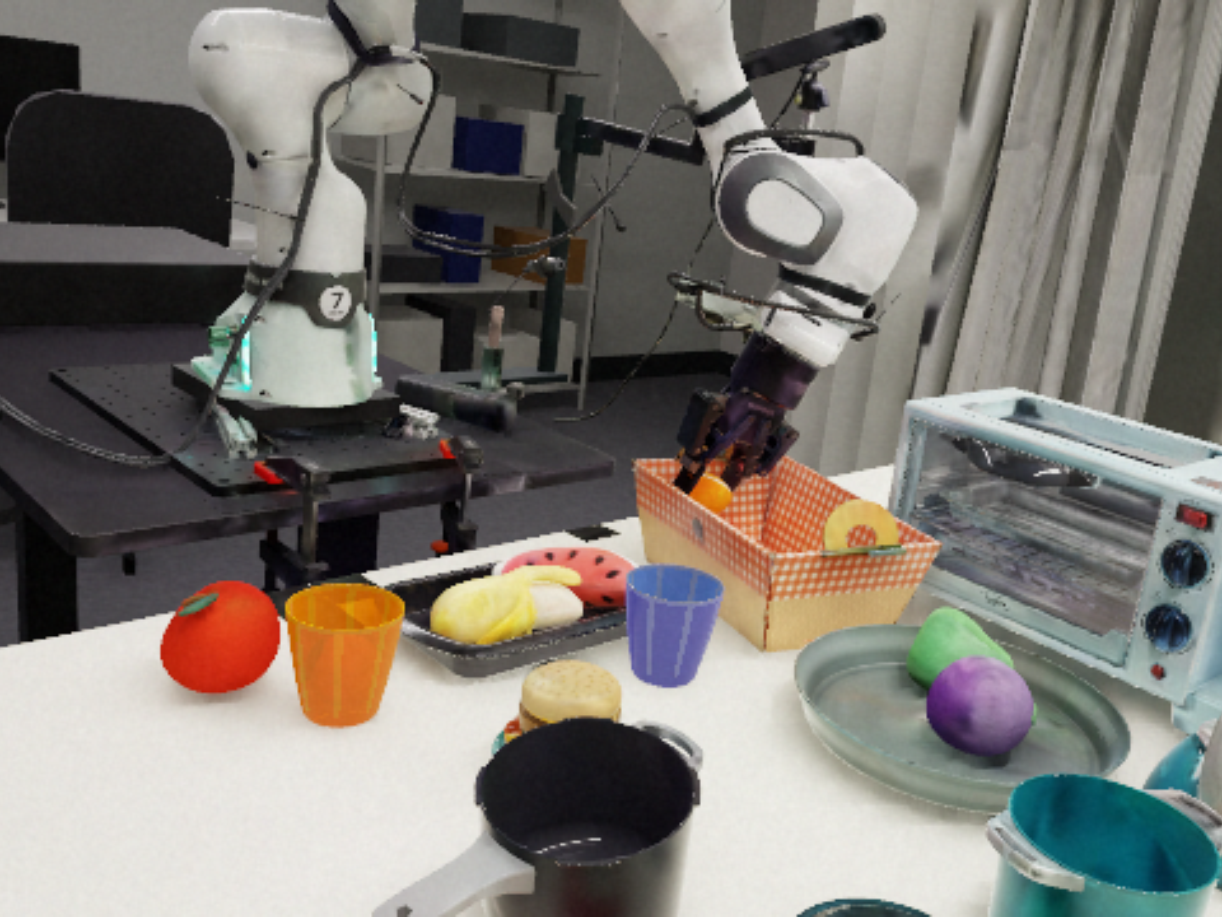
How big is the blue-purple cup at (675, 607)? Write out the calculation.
Physical size ~ 10.1 cm
Endpoints: (675, 563), (675, 687)
Size in the image = 687 - 563 = 124 px
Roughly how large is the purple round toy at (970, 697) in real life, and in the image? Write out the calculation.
Physical size ~ 7.4 cm
Endpoints: (943, 670), (1018, 744)
Size in the image = sqrt((1018 - 943)**2 + (744 - 670)**2) = 105 px
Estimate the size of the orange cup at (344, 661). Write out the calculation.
Physical size ~ 10.2 cm
Endpoints: (344, 583), (344, 727)
Size in the image = 727 - 583 = 144 px
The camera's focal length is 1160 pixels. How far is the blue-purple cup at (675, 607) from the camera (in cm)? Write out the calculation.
Distance = focal length * physical size / size in the image = 1160 * 10.1 / 124 = 94.5 cm
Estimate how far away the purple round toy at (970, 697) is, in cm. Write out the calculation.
Distance = focal length * physical size / size in the image = 1160 * 7.4 / 105 = 81.8 cm
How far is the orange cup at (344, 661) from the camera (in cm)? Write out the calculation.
Distance = focal length * physical size / size in the image = 1160 * 10.2 / 144 = 82.2 cm
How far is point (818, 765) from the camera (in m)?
0.82
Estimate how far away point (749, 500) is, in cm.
121.7
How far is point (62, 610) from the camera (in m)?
1.99
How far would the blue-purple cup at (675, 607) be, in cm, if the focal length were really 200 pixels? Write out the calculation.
Distance = focal length * physical size / size in the image = 200 * 10.1 / 124 = 16.3 cm
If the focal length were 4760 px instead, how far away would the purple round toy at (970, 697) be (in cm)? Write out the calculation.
Distance = focal length * physical size / size in the image = 4760 * 7.4 / 105 = 335.5 cm
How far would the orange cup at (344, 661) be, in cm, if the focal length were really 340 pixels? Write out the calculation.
Distance = focal length * physical size / size in the image = 340 * 10.2 / 144 = 24.1 cm
